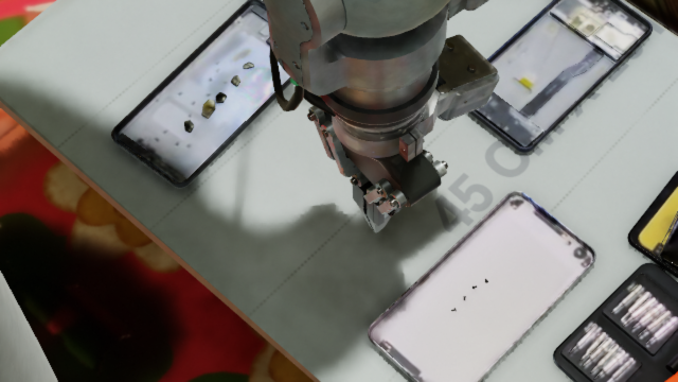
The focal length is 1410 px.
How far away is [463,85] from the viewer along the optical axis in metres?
0.823

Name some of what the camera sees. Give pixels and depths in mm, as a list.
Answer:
- pink phone back cover (527, 239): 964 mm

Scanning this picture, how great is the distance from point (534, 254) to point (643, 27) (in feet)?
0.676

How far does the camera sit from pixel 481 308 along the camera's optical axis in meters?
0.940

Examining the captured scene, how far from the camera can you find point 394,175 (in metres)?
0.821

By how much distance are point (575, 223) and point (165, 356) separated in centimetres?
35.4

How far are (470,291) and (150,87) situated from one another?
28.2cm

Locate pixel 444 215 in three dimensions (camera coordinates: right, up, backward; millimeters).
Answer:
(73, -17, -977)

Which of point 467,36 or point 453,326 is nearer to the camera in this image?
point 453,326

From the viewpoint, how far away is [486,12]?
106.0 cm

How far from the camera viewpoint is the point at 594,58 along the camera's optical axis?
1033 mm

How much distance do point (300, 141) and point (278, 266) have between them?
0.100m

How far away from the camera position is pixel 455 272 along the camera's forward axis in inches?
37.52

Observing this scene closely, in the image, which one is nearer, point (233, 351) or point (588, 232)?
point (588, 232)

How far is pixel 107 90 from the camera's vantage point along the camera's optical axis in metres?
1.034

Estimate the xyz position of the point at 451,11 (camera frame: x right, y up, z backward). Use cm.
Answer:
(6.0, 9.5, -74.8)

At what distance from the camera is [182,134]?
1011 millimetres
